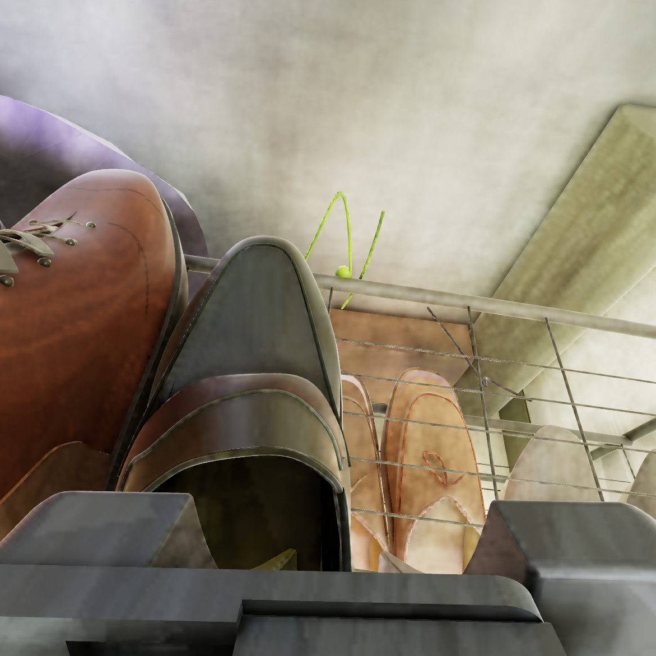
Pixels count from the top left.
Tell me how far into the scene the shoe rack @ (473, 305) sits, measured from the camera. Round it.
Around 31 cm
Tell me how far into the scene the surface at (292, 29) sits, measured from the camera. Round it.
Around 37 cm
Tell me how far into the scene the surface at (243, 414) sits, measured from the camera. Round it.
Around 13 cm
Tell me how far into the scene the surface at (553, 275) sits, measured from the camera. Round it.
Around 50 cm
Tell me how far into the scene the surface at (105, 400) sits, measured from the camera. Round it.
Around 18 cm
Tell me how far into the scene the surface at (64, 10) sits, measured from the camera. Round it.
Around 38 cm
